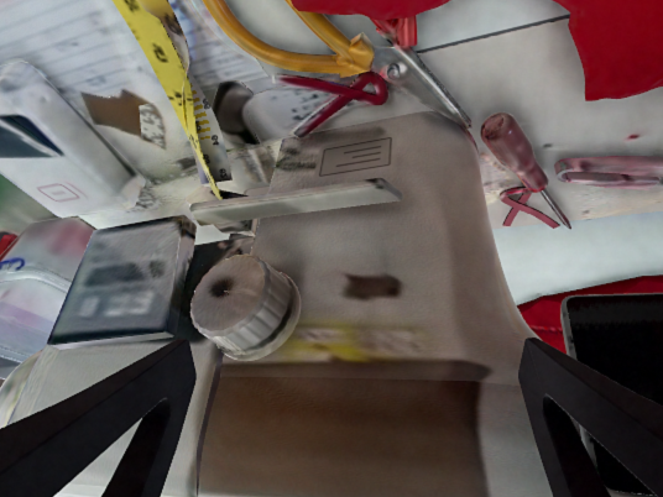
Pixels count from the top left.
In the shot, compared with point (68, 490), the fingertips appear higher.
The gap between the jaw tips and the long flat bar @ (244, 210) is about 5.1 inches.
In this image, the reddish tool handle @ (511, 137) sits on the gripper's right.
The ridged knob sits 3.1 inches from the gripper's fingertips.
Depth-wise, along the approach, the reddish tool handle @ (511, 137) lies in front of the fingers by 5.8 inches.
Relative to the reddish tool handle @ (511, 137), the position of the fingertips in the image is lower.
